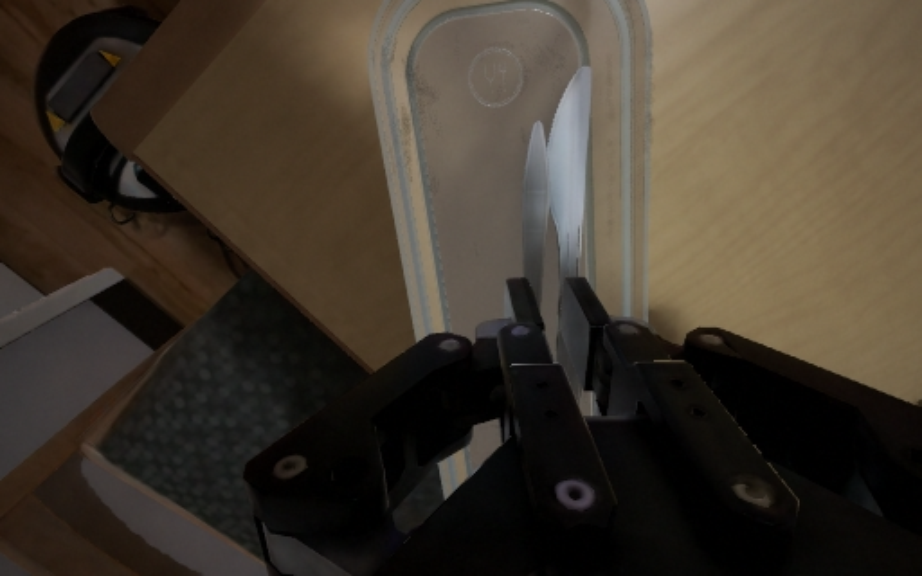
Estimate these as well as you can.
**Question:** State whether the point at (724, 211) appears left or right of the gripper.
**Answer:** Right

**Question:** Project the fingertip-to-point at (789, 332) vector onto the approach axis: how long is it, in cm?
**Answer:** 5.2 centimeters

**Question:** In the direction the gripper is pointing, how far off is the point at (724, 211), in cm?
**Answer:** 5.3 centimeters

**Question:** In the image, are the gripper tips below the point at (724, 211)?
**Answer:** Yes

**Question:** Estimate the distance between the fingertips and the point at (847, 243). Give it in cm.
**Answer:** 15.3 centimeters

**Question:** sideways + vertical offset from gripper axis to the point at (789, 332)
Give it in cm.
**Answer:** Right by 12.8 centimeters; down by 3.8 centimeters

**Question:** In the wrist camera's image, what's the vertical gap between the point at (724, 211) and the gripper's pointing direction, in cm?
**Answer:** Up by 2.0 centimeters

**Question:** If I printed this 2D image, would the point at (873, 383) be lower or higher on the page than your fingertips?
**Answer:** Lower

